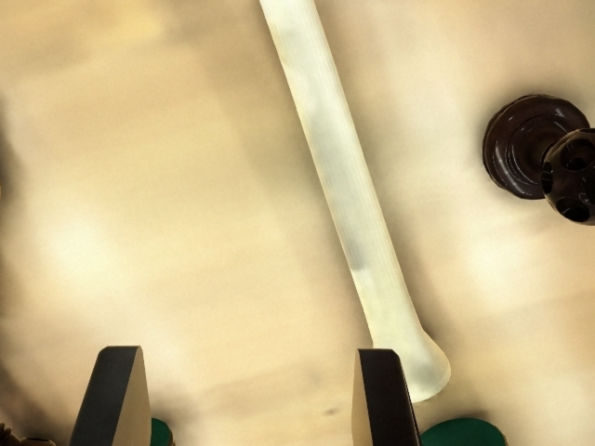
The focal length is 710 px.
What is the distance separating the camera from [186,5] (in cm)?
19.1

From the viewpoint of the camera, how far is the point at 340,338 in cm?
21.5

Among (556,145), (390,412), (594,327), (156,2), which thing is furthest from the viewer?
(594,327)

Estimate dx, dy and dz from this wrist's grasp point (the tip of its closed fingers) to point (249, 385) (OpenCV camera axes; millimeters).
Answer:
(-7, 23, 101)

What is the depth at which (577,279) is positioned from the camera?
0.684 ft

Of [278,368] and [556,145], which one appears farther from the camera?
[278,368]

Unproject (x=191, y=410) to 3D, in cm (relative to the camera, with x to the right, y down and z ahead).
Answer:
(-3.3, 5.9, 22.2)

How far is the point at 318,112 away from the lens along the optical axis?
16.7 cm

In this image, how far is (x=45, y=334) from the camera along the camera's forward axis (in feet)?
0.71

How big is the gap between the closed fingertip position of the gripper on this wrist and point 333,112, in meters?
0.07

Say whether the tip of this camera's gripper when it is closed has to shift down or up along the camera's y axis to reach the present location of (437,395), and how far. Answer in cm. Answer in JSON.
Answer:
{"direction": "down", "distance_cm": 2.6}

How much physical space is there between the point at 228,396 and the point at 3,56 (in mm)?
120

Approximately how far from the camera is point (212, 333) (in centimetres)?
21.5

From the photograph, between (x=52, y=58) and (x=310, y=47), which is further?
(x=52, y=58)

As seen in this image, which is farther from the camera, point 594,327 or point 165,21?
point 594,327

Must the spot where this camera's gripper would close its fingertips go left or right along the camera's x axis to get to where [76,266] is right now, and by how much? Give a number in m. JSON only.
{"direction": "left", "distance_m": 0.059}

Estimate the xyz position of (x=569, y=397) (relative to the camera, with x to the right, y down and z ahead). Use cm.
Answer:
(8.3, 5.3, 21.8)

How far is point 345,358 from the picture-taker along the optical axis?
0.22 metres

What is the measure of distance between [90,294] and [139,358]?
109mm

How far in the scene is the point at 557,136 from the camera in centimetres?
18.0

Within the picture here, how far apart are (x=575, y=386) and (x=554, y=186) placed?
91 mm

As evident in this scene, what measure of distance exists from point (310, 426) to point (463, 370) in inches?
1.99

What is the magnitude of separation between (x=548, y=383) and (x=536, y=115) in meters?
0.08

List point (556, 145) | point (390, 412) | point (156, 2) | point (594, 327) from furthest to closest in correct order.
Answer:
point (594, 327)
point (156, 2)
point (556, 145)
point (390, 412)

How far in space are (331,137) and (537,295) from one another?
86 mm

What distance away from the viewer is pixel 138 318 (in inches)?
8.44

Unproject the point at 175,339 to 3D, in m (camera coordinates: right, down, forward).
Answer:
(-0.038, 0.036, 0.216)
